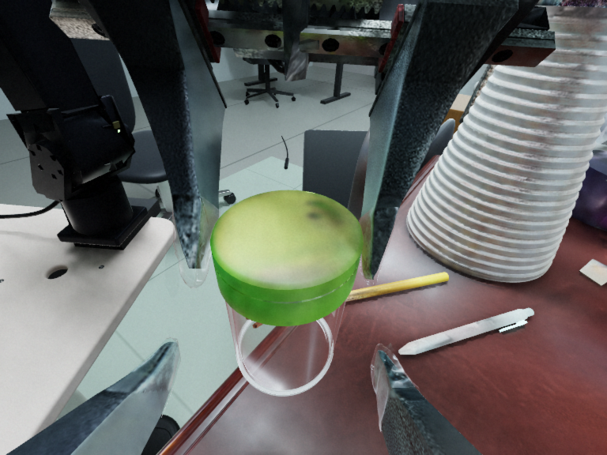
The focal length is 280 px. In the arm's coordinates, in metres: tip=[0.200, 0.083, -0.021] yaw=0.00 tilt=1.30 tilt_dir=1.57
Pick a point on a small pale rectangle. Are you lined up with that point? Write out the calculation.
Small pale rectangle: pixel (593, 267)
Going straight down, the gripper lands at: (277, 393)
Error right in the picture ≈ 0.340 m
Error up in the picture ≈ 0.181 m
Picture right, in the arm's axes = (cos(yaw), sin(yaw)) = (cos(0.00), sin(0.00)) = (1.000, 0.000)
Picture up, in the arm's axes = (-sin(yaw), cos(yaw)) = (0.000, 1.000)
Move = error right × picture right + error up × picture up = 0.340 × (1.000, 0.000) + 0.181 × (0.000, 1.000) = (0.340, 0.181) m
New position = tip + move = (0.200, 0.083) + (0.340, 0.181) = (0.540, 0.264) m
Distance to move = √(0.340² + 0.181²) = 0.385 m
Lined up (within 0.02 m)? 0.385 ≥ 0.02, so no
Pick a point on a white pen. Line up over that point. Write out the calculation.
White pen: pixel (485, 327)
Going straight down, the gripper lands at: (277, 393)
Error right in the picture ≈ 0.170 m
Error up in the picture ≈ 0.092 m
Picture right, in the arm's axes = (cos(yaw), sin(yaw)) = (cos(0.00), sin(0.00)) = (1.000, 0.000)
Picture up, in the arm's axes = (-sin(yaw), cos(yaw)) = (0.000, 1.000)
Move = error right × picture right + error up × picture up = 0.170 × (1.000, 0.000) + 0.092 × (0.000, 1.000) = (0.170, 0.092) m
New position = tip + move = (0.200, 0.083) + (0.170, 0.092) = (0.370, 0.175) m
Distance to move = √(0.170² + 0.092²) = 0.193 m
Lined up already (within 0.02 m)? 0.193 ≥ 0.02, so no
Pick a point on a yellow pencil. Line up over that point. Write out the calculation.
Yellow pencil: pixel (360, 295)
Going straight down, the gripper lands at: (277, 393)
Error right in the picture ≈ 0.067 m
Error up in the picture ≈ 0.122 m
Picture right, in the arm's axes = (cos(yaw), sin(yaw)) = (cos(0.00), sin(0.00)) = (1.000, 0.000)
Picture up, in the arm's axes = (-sin(yaw), cos(yaw)) = (0.000, 1.000)
Move = error right × picture right + error up × picture up = 0.067 × (1.000, 0.000) + 0.122 × (0.000, 1.000) = (0.067, 0.122) m
New position = tip + move = (0.200, 0.083) + (0.067, 0.122) = (0.267, 0.205) m
Distance to move = √(0.067² + 0.122²) = 0.139 m
Lined up already (within 0.02 m)? 0.139 ≥ 0.02, so no
